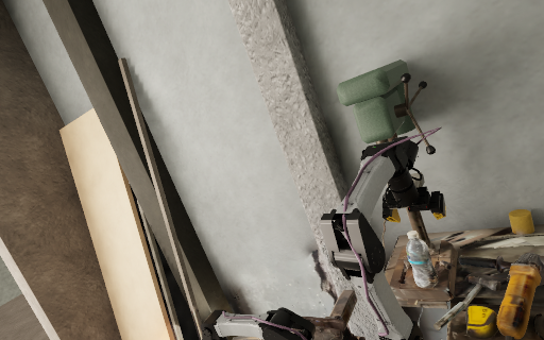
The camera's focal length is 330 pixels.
**Question:** am i right that the flat pale rectangular sheet at x=529, y=240 is further from camera than the angle grinder at x=538, y=274
A: Yes
B: No
**Answer:** A

**Question:** am i right that point x=136, y=126 is further from camera than point x=353, y=264
A: No
B: Yes
**Answer:** B

**Question:** am i right that point x=395, y=215 is further from camera than point x=370, y=163
A: Yes
B: No
**Answer:** A

**Question:** am i right that point x=398, y=275 is further from camera than point x=169, y=191
A: Yes
B: No
**Answer:** B

**Question:** Camera distance of point x=125, y=156?
A: 202cm
B: 142cm
C: 412cm
D: 289cm
**Answer:** A

**Question:** How far would I have to move to get from point x=169, y=191 to the flat pale rectangular sheet at x=529, y=240 in a straight line?
A: 560cm
B: 180cm
C: 988cm
D: 318cm
**Answer:** B

